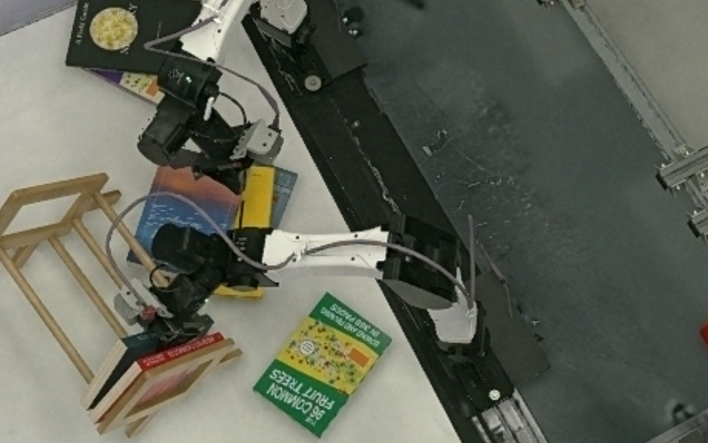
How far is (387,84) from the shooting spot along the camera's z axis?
7.314 feet

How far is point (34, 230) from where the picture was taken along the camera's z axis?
6.638ft

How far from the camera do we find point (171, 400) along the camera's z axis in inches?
77.73

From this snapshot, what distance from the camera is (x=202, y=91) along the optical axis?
70.50 inches

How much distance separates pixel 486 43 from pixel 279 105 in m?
0.385

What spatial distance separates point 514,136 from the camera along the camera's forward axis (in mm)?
2204

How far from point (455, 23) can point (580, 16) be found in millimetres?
232

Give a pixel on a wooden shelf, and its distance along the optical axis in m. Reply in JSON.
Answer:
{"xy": [90, 182], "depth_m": 2.001}

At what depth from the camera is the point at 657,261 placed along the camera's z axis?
7.011 feet

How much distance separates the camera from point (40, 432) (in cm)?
200.3

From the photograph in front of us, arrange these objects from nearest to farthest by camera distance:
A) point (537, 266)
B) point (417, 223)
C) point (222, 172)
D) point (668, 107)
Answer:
point (417, 223)
point (222, 172)
point (537, 266)
point (668, 107)

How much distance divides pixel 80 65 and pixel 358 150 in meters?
0.500

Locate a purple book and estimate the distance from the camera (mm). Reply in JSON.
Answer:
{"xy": [134, 84], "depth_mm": 2192}

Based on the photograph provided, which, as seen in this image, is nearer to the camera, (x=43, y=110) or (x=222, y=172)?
(x=222, y=172)

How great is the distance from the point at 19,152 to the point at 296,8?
54.1 centimetres

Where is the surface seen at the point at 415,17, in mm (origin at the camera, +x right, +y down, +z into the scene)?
(110, -364, 2277)

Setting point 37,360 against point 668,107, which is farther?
point 668,107

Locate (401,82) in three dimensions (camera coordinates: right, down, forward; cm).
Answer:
(8.4, -24.3, 223.1)

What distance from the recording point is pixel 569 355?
2076 mm
